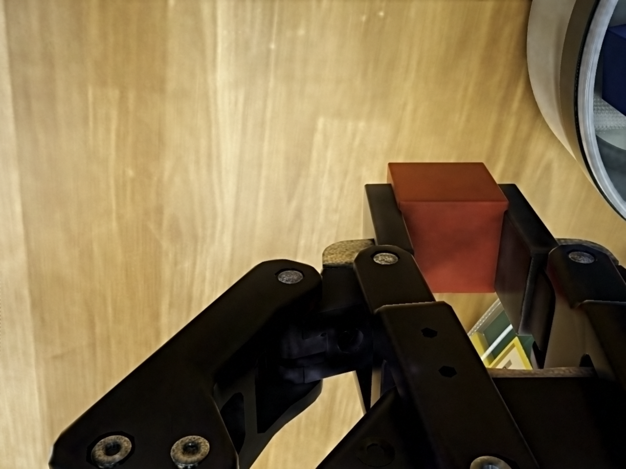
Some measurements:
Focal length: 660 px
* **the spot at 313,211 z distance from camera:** 25.8 cm
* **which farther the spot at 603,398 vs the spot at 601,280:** the spot at 601,280
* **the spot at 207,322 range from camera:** 10.7 cm
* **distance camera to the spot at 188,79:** 23.1 cm
